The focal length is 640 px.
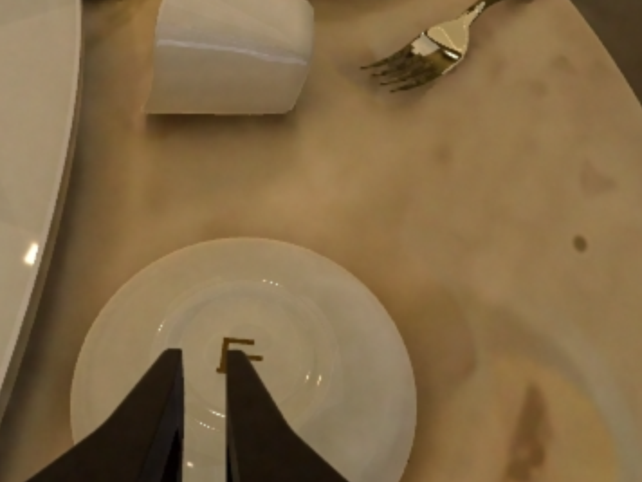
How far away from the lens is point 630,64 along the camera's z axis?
74.7 centimetres

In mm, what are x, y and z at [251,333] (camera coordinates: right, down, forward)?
(-20, 27, 183)

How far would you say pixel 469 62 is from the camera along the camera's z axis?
318 millimetres

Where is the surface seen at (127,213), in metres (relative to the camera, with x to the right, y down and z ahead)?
(-0.078, -0.010, 0.250)

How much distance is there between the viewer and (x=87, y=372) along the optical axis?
7.16 inches

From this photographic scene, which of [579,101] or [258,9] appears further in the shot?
[579,101]

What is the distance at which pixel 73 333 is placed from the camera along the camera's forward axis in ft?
0.722

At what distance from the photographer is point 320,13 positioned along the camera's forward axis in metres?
0.329

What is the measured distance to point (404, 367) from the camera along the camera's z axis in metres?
0.198

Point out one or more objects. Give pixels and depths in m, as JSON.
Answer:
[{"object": "silver fork", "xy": [440, 55], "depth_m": 0.315}, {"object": "white cup", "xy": [249, 56], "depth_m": 0.243}]

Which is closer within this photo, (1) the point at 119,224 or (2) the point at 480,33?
(1) the point at 119,224

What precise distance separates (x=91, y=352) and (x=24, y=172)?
81mm

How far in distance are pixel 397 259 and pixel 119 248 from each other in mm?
109

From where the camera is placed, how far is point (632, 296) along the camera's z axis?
25.1 centimetres

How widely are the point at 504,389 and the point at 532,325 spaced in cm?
3.0

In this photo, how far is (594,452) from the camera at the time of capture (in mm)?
215

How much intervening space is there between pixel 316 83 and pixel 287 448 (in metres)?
0.245

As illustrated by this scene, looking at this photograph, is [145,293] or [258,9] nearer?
[145,293]
